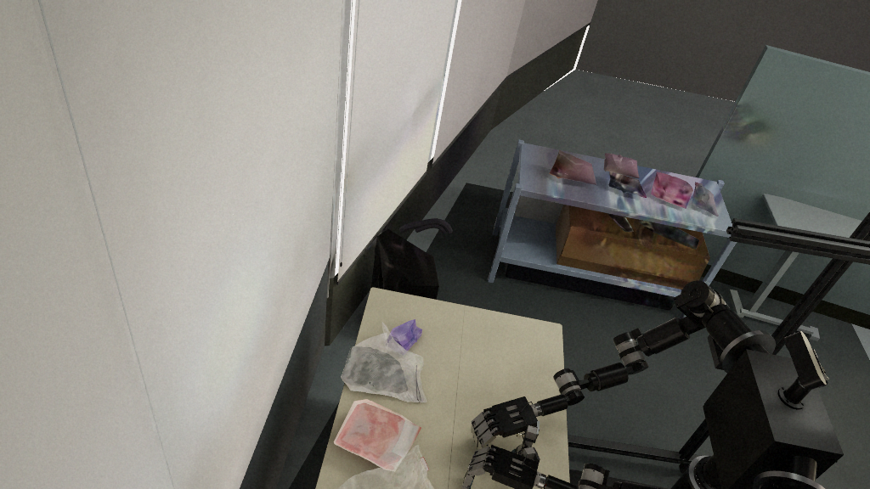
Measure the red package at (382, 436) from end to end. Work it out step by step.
Actual span ≈ 22.6 cm
Endpoints: (345, 418), (408, 449)
Span in the image = √((408 - 345)² + (449 - 418)²) = 70 px
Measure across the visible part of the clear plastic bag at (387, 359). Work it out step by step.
Actual span ≈ 27.1 cm
Endpoints: (349, 352), (422, 367)
Span in the image = √((422 - 349)² + (367 - 352)²) = 75 px
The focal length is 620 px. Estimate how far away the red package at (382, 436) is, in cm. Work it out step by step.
Distance from the camera = focal length × actual span / span in the image = 620 × 22.6 / 70 = 200.2 cm
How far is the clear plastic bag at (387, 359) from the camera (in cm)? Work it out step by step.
Distance from the camera = focal length × actual span / span in the image = 620 × 27.1 / 75 = 224.0 cm
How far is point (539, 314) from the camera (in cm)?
365.0
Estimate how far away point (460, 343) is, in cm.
240.2
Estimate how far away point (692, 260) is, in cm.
349.4
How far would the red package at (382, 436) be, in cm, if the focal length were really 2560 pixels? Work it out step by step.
Distance from the camera = focal length × actual span / span in the image = 2560 × 22.6 / 70 = 826.5 cm
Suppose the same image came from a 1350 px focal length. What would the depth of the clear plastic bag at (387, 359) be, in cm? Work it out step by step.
Distance from the camera = focal length × actual span / span in the image = 1350 × 27.1 / 75 = 487.8 cm
